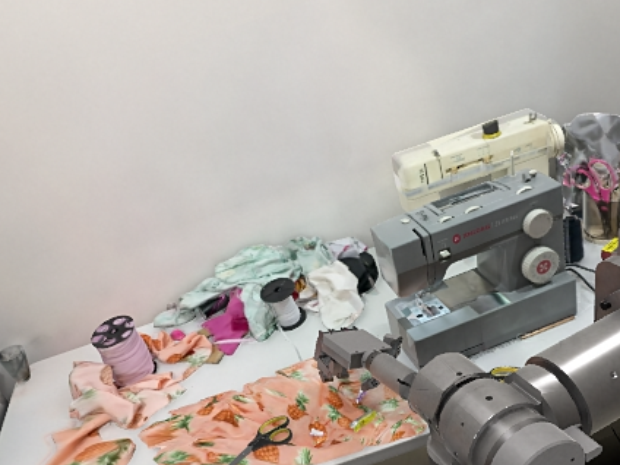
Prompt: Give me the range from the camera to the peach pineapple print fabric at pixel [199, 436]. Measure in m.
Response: 1.24 meters.

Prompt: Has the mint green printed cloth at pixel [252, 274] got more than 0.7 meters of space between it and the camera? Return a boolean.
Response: True

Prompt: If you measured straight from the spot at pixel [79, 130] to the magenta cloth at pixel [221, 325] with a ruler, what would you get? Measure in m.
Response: 0.60 meters.

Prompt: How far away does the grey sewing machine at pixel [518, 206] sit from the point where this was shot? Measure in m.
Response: 1.20 meters.

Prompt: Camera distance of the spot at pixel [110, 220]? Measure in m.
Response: 1.56 meters.

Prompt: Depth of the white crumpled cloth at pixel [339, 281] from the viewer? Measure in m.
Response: 1.53 meters.

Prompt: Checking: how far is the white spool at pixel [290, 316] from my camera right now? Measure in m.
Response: 1.50 meters.

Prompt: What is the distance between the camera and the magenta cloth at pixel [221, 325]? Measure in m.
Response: 1.56 meters.

